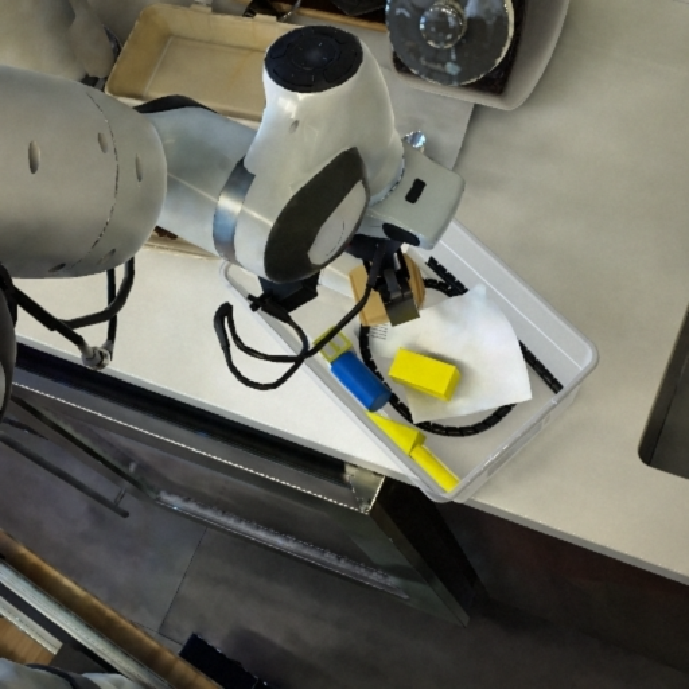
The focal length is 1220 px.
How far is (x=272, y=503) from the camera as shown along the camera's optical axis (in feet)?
4.96

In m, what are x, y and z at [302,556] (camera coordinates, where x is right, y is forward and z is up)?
(-0.065, 1.883, -0.327)

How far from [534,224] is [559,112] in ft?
0.44

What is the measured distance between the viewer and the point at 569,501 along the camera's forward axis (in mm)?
1135

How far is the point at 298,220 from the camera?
33.03 inches

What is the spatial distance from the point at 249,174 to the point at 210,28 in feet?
2.05

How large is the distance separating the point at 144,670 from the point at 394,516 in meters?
0.34

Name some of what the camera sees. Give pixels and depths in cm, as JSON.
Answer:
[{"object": "white paper napkin", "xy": [479, 342], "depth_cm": 119.2}, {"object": "yellow rectangular block", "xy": [417, 366], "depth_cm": 118.2}]

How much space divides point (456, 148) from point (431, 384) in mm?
277

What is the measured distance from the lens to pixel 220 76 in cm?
140.0

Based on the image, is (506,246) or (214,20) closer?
(506,246)

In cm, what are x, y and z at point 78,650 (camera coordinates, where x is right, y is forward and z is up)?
(-24.5, 112.4, -28.2)

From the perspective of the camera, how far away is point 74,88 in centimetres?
63.3

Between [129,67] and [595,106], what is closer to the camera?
[595,106]

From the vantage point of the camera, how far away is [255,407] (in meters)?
1.24

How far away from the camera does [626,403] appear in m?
1.16

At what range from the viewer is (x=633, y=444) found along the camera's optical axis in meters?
1.14

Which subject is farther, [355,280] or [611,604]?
[611,604]
